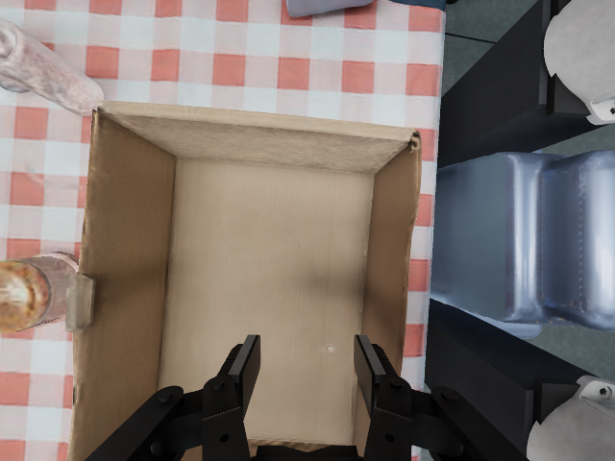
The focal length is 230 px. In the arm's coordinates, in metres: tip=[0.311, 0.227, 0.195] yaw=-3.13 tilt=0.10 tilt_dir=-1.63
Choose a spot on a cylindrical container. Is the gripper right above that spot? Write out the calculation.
Cylindrical container: pixel (31, 71)
Spot straight below the gripper: (306, 291)
Gap right in the image ~ -0.255 m
Gap up in the image ~ 0.220 m
Image right, in the arm's axes = (cos(yaw), sin(yaw)) = (cos(-3.13), sin(-3.13)) = (-1.000, -0.012)
Image up, in the arm's axes = (-sin(yaw), cos(yaw)) = (0.012, -1.000)
Move = gap right * image right + gap up * image up = -0.255 * (-1.000, -0.012) + 0.220 * (0.012, -1.000) = (0.258, -0.217) m
New position = tip + move = (0.311, 0.227) + (0.258, -0.217) = (0.569, 0.010) m
Distance to move = sqrt(0.258**2 + (-0.217)**2) = 0.337 m
Lined up (within 0.02 m)? 0.337 >= 0.02, so no
